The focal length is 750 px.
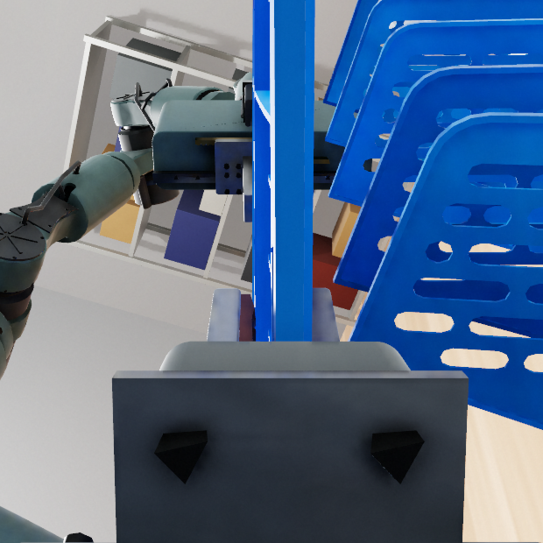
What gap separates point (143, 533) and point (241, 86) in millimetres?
607

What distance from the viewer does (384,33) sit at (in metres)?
0.379

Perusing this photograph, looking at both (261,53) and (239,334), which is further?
(261,53)

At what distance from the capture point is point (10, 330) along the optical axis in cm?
67.4

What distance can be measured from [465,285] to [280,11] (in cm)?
16.9

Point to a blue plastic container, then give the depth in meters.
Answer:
(476, 158), 0.193 meters

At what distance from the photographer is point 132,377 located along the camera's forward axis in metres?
0.057

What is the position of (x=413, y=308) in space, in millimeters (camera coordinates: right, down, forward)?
(40, 11, 214)

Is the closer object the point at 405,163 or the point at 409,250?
the point at 409,250

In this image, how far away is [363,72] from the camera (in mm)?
389

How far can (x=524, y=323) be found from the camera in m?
0.275

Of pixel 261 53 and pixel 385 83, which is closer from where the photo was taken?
pixel 261 53

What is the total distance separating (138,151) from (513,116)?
0.784 m

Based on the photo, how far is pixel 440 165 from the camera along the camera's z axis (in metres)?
0.195

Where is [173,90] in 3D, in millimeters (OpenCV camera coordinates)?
(-108, -201, 829)

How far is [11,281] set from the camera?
0.661 meters

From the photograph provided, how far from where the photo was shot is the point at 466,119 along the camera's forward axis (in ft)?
0.618

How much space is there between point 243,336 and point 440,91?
131 millimetres
